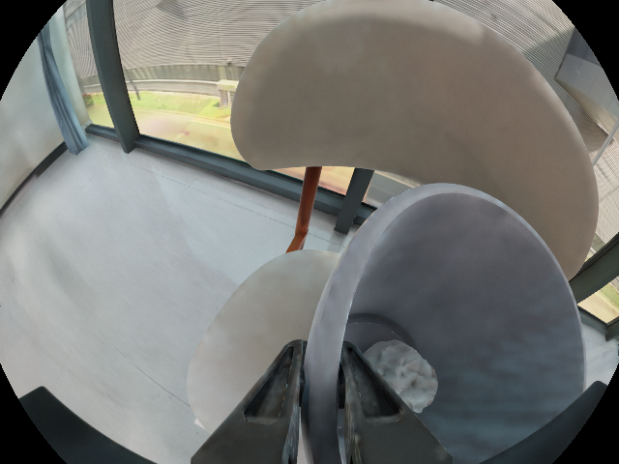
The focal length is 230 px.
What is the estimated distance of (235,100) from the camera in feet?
0.616

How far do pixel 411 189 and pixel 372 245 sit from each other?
0.048 meters

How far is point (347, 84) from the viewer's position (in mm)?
198

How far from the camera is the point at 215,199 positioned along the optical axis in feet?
3.340

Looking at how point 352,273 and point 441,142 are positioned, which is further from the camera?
point 441,142

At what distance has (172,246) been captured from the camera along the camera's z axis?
33.19 inches

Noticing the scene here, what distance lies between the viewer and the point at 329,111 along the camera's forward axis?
0.718ft

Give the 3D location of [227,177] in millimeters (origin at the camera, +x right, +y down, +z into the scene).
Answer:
(-421, -281, 1120)

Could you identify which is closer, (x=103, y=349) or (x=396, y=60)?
(x=396, y=60)

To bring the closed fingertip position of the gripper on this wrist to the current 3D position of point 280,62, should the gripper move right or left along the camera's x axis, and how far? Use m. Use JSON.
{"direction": "left", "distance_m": 0.031}

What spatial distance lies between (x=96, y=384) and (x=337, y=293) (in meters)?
1.025

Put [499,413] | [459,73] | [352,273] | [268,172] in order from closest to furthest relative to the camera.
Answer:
[352,273] → [499,413] → [459,73] → [268,172]

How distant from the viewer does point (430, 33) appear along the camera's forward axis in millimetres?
148

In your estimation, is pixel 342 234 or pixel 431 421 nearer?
pixel 431 421

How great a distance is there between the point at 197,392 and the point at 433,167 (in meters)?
0.445

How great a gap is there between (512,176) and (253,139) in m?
0.299

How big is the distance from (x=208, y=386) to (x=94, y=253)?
3.287 ft

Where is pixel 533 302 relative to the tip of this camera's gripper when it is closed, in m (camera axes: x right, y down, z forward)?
(0.195, 0.013, 0.041)

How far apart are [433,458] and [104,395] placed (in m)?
1.017

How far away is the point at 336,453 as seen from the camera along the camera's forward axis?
0.046 m

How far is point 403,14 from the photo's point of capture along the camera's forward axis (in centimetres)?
14.0

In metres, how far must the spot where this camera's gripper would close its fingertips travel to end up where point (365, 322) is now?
0.241

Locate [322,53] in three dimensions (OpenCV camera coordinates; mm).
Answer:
(12, -165, 170)

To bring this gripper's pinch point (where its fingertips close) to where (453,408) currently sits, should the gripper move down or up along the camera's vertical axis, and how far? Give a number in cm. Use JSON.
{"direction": "down", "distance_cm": 15.1}

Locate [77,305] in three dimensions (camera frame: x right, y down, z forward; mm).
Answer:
(-987, 315, 594)

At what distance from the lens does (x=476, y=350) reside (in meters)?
0.188

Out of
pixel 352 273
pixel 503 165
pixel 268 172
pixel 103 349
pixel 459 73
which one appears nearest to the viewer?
pixel 352 273
